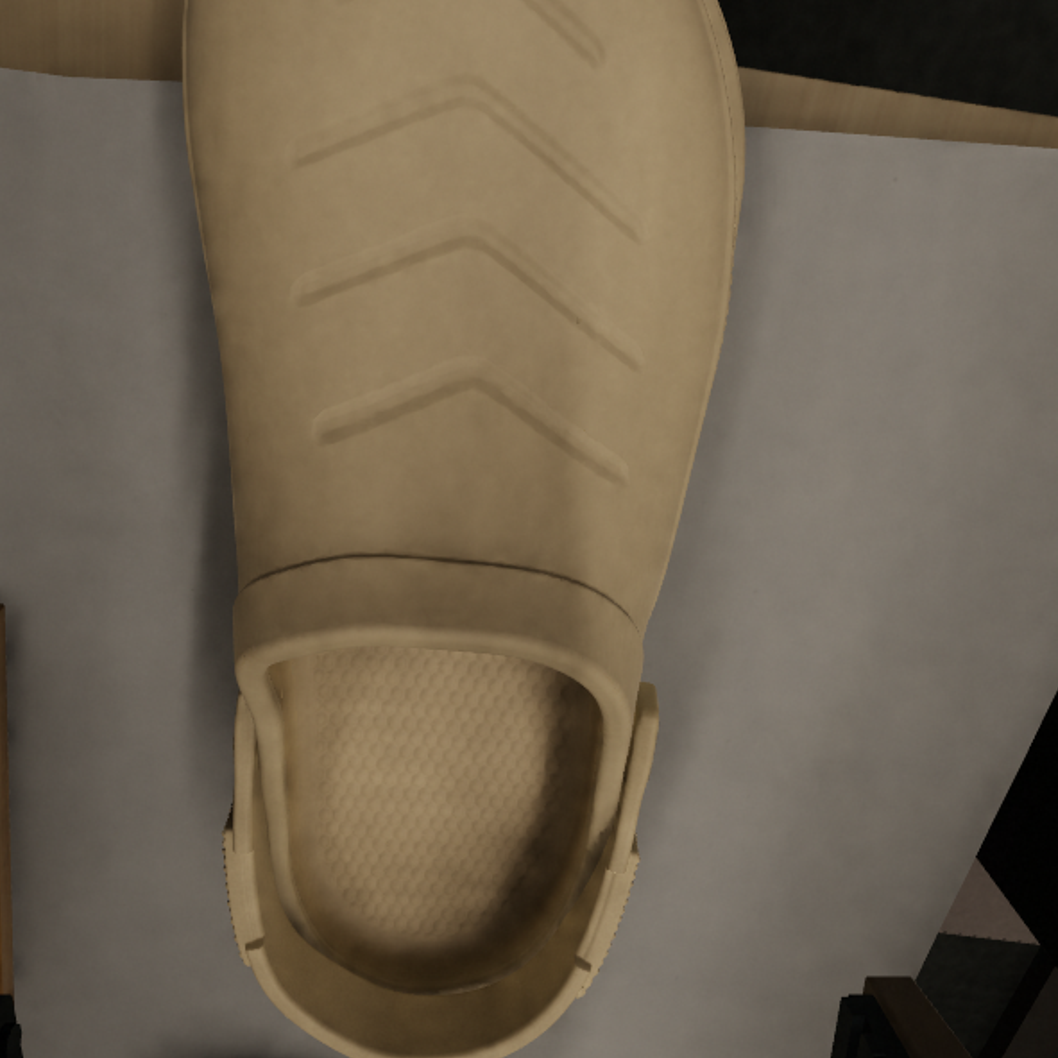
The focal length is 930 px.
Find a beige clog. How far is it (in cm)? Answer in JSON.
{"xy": [392, 344], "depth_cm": 14.7}
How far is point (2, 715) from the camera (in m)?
0.260
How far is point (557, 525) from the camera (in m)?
0.149
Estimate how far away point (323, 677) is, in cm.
21.9
